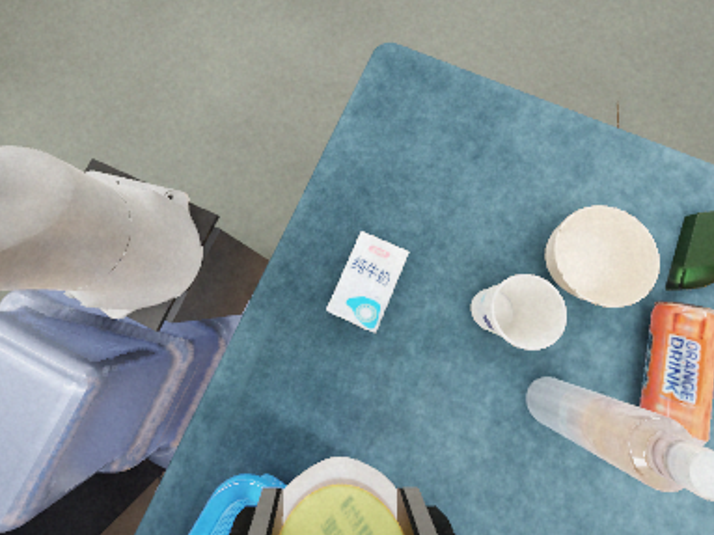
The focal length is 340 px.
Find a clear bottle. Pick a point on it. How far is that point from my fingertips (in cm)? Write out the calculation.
Where the fingertips would meet: pixel (340, 525), depth ≈ 11.3 cm
Clear bottle: pixel (563, 407), depth ≈ 35.5 cm
Forward = object depth − fingertip depth = 35.5 − 11.3 = 24.2 cm
Right of the fingertips ≈ 24.1 cm
Down from the fingertips ≈ 8.0 cm
Distance = √(forward² + right² + down²) = √(24.2² + 24.1² + 8.0²) = 35.1 cm
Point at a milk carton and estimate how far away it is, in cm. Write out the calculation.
Position in the image: (375, 256)
Edges: (350, 321), (385, 240)
Span in the image = √((385 − 350)² + (321 − 240)²) = 88 px
Real span ≈ 10.7 cm
Distance from the camera = focal length × real span ÷ span in the image = 340 × 10.7 ÷ 88 = 41.3 cm
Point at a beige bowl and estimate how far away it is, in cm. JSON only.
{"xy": [604, 273], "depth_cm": 44.1}
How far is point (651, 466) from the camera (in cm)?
26.9
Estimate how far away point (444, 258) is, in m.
0.459
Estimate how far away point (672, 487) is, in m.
0.268
